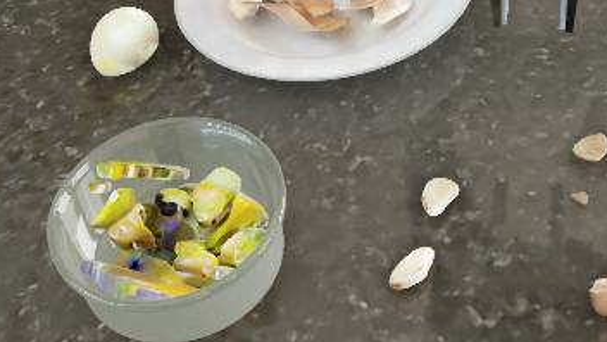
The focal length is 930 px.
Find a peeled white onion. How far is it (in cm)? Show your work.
Position in the image: (128, 30)
Endpoints: (91, 41), (158, 41)
Span in pixels = 158 - 91 = 67 px
Real span: about 5.1 cm
Distance from the camera = focal length * real span / span in pixels = 930 * 5.1 / 67 = 70.8 cm
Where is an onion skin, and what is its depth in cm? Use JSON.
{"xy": [323, 19], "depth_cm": 69.3}
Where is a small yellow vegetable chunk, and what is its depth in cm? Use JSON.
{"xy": [204, 265], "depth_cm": 51.2}
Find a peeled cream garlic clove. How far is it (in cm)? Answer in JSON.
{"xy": [400, 277], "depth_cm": 50.5}
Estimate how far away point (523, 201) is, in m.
0.546
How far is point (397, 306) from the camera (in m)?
0.508
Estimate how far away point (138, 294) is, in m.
0.494
